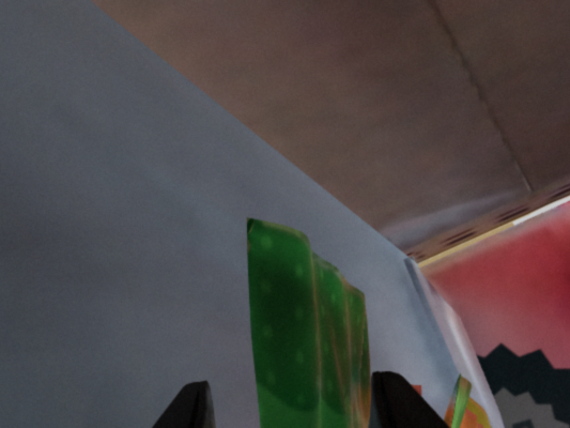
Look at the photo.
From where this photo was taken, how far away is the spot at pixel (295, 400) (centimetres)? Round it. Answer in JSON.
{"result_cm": 15}
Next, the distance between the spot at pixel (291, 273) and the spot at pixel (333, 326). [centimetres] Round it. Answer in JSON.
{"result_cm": 4}
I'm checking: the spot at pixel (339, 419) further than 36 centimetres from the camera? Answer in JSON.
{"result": false}
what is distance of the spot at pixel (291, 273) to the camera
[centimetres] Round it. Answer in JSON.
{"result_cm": 15}
